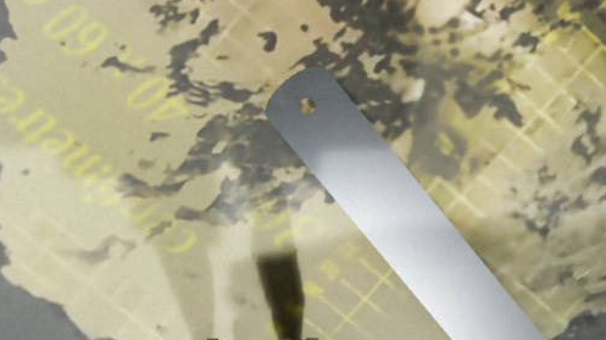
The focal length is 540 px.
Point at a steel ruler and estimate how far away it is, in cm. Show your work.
Pixel: (399, 217)
Edges: (414, 294), (471, 247)
Size in the image = √((471 - 414)² + (294 - 247)²) = 74 px
Real size ≈ 2.6 cm
Distance = focal length × real size / size in the image = 540 × 2.6 / 74 = 19.0 cm
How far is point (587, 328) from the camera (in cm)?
19.6
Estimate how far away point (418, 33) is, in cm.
18.2
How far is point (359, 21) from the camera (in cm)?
18.1
